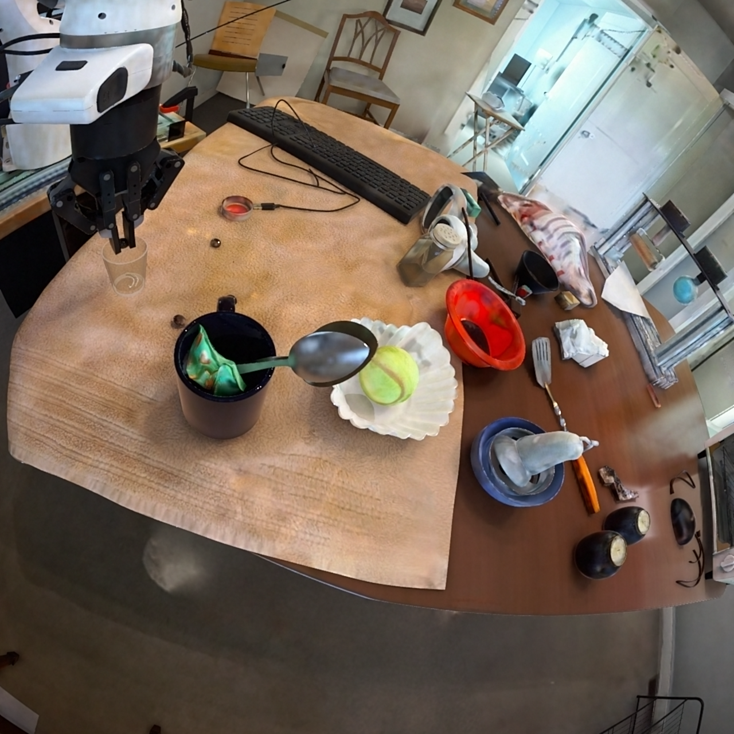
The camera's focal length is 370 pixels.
Length of the straight line joining the point at (350, 223) and the black keyboard at (372, 187) in cm? -> ~10.4 cm
Check whether the distance from the camera to the black keyboard at (372, 187) is below 40 cm. Write 1 for yes and 0 for no. -> 0
Is the metal spoon at (319, 355) in front of the point at (509, 457), as seen from the camera? Write 1 for yes and 0 for no. -> 1
Camera distance of the point at (358, 644) in cm? -> ~89.8 cm
